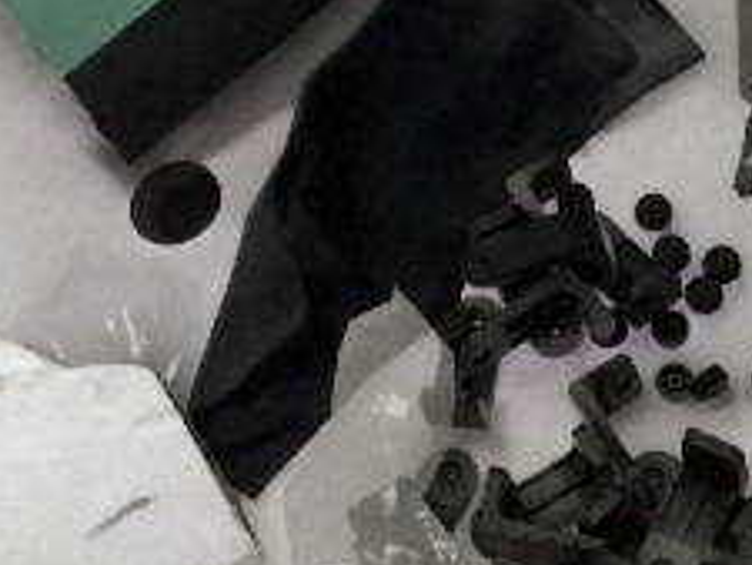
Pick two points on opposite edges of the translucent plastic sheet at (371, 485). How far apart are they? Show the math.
Real size ≈ 9.1 cm
Endpoints: (281, 501), (434, 475)
Size in the image = √((434 - 281)² + (501 - 475)²) = 155 px
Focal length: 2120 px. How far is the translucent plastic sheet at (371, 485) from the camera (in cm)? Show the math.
Distance = focal length × real size / size in the image = 2120 × 9.1 / 155 = 124.5 cm
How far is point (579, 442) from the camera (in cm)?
117.0
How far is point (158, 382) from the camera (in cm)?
127.2
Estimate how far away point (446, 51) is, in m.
1.364
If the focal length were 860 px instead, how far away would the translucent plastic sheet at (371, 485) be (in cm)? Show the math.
Distance = focal length × real size / size in the image = 860 × 9.1 / 155 = 50.5 cm
